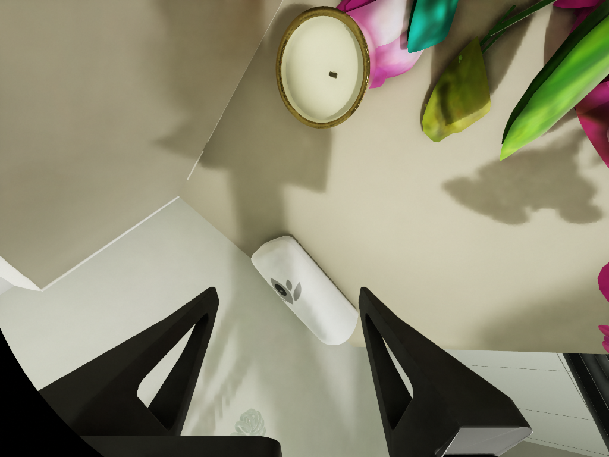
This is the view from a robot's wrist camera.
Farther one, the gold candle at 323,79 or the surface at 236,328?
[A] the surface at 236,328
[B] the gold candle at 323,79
A

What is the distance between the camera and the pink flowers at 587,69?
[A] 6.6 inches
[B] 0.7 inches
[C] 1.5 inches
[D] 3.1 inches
D

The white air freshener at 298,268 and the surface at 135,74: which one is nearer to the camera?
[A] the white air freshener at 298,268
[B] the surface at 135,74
B

